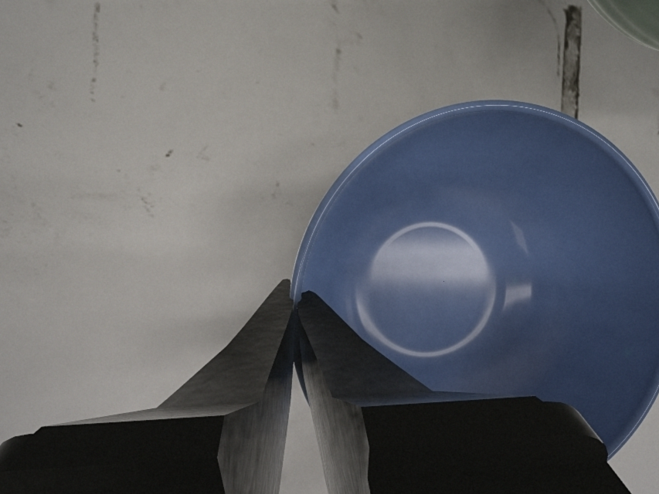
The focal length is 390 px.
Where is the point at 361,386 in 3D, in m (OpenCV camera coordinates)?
(0.006, 0.027, 0.075)

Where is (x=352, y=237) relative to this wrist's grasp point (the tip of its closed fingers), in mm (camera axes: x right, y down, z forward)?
(21, -23, 36)

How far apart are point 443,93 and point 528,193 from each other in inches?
3.54

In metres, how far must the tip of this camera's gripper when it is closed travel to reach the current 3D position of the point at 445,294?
0.081

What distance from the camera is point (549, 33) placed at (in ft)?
0.784

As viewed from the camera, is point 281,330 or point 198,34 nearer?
point 281,330

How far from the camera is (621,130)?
251mm

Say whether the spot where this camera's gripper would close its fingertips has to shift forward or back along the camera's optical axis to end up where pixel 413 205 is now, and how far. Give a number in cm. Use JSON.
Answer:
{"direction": "forward", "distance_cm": 4.3}

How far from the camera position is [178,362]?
193mm

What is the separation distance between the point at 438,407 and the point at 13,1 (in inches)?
9.73

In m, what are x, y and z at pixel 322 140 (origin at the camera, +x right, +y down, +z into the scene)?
(-0.004, -0.058, 0.208)

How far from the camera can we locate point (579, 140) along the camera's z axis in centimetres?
13.3

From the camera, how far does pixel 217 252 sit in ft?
0.645

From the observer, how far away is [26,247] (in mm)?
177

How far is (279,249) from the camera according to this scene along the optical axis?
0.668 ft

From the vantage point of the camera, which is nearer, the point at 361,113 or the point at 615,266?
the point at 615,266

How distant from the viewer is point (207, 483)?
4.8 centimetres

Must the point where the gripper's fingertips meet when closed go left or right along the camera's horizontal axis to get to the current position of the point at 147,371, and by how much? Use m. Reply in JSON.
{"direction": "left", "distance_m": 0.080}

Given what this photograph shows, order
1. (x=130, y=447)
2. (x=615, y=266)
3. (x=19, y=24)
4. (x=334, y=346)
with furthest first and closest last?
(x=19, y=24) → (x=615, y=266) → (x=334, y=346) → (x=130, y=447)

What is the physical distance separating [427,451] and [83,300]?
0.619 feet

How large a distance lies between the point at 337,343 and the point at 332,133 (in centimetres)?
14.6

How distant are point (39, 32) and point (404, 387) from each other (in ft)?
0.740

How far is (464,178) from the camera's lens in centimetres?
16.7

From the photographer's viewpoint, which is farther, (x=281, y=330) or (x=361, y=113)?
(x=361, y=113)

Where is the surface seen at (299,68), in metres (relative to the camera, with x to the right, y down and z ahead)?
(-0.016, -0.096, 0.205)

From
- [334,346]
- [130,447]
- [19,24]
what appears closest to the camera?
[130,447]

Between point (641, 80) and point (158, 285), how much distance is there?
315mm
